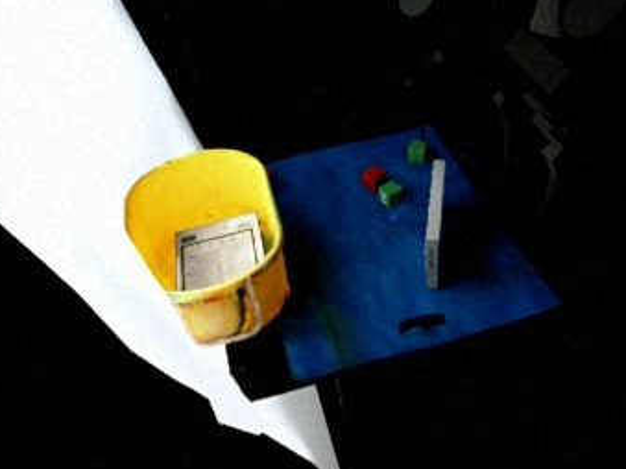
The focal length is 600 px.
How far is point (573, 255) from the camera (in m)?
1.71
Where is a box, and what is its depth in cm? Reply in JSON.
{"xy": [436, 211], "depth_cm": 83.9}
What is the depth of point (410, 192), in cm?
102.6
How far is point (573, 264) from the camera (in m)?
1.74
